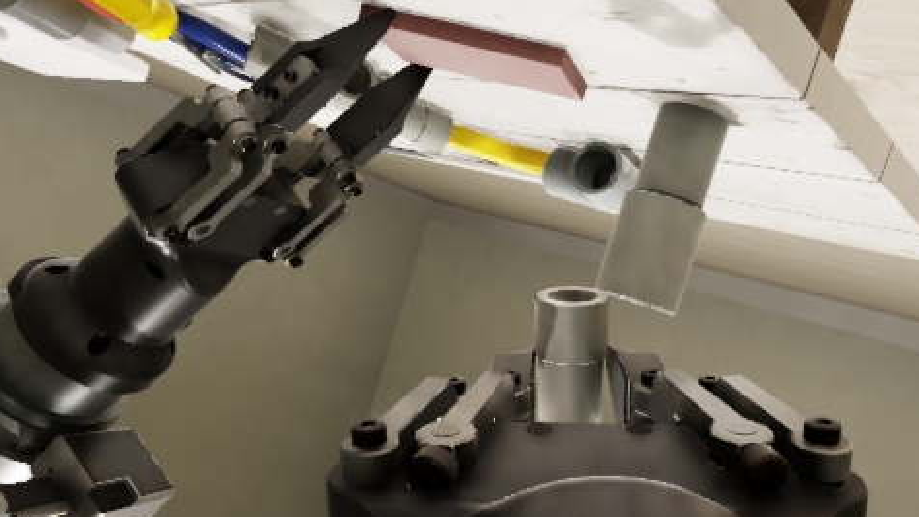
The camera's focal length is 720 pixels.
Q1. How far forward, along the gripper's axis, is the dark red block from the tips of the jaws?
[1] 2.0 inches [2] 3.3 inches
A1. [1] 2.0 inches

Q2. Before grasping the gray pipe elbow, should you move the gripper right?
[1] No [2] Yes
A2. [2] Yes

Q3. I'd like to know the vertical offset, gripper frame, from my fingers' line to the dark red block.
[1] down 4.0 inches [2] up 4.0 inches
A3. [2] up 4.0 inches

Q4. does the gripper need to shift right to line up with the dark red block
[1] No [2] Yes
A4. [1] No

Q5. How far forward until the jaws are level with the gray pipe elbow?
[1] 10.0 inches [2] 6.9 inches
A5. [2] 6.9 inches

